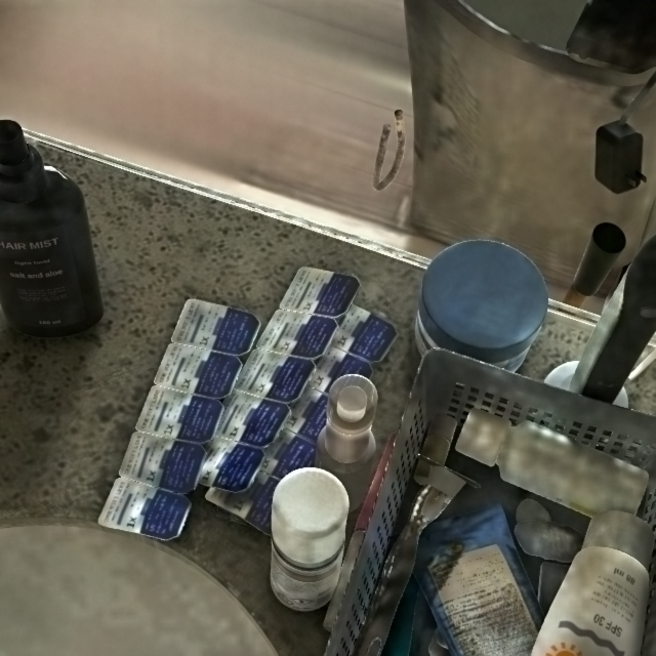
As the crow flies, the surface at [322, 648] to the surface at [319, 33] is 142.0 cm.
Comparing the surface at [195, 244] with the surface at [319, 33], the nearer to the camera is the surface at [195, 244].
The camera is separated from the surface at [82, 119] by 180.5 cm.
Going straight from the surface at [299, 252] to the surface at [82, 119] covers 114.3 cm.
The surface at [322, 648] has a depth from the camera of 63.3 cm.
